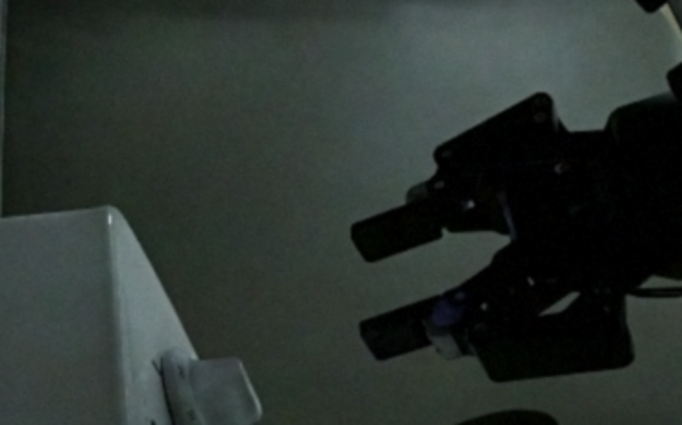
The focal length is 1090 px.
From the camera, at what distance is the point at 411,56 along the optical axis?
99.7 cm

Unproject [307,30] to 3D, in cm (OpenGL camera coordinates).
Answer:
(-3.1, 16.9, -101.4)

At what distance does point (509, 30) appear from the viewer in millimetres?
1037

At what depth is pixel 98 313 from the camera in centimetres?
40.7

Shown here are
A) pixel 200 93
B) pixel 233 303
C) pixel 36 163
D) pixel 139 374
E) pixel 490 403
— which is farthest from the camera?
pixel 200 93

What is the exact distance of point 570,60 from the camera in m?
1.01

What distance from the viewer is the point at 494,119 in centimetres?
49.1

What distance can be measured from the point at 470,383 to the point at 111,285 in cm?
37.3

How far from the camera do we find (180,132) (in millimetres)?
899

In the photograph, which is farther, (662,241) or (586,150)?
(586,150)

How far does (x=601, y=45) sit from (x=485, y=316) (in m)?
0.67

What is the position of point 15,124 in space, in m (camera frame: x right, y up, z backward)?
(-0.265, 0.071, -0.891)

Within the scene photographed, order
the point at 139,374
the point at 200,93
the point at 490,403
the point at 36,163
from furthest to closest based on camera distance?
the point at 200,93 → the point at 36,163 → the point at 490,403 → the point at 139,374

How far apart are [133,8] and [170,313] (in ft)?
1.91

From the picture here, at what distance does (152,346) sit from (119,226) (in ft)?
0.17

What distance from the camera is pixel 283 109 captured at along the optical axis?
0.93 meters

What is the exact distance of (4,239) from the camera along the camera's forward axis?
0.44 metres

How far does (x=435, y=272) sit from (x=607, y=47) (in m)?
0.35

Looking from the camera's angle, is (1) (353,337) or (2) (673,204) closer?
(2) (673,204)

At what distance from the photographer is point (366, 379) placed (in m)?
0.73

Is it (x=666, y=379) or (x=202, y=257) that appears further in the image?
(x=202, y=257)

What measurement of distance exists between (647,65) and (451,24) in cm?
18.6

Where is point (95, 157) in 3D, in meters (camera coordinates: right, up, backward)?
(-0.195, 0.043, -0.869)
